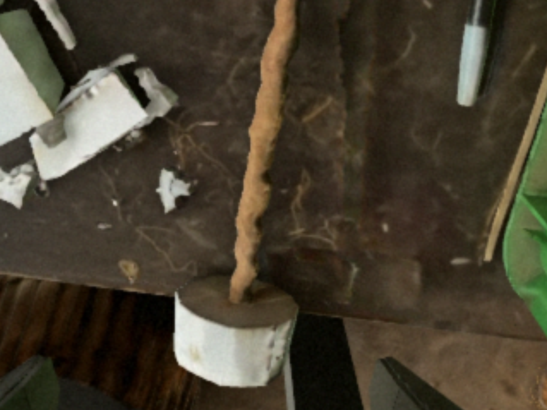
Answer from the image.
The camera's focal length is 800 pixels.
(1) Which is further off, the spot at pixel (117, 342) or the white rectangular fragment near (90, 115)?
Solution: the spot at pixel (117, 342)
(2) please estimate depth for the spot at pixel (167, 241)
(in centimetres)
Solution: approx. 42.1 cm
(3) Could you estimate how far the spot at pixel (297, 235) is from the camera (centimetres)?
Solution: approx. 42.3 cm
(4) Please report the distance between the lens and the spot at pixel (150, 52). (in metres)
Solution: approx. 0.384 m
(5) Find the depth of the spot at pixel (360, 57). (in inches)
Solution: approx. 15.3 in
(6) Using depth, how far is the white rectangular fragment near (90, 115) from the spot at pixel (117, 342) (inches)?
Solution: approx. 19.1 in
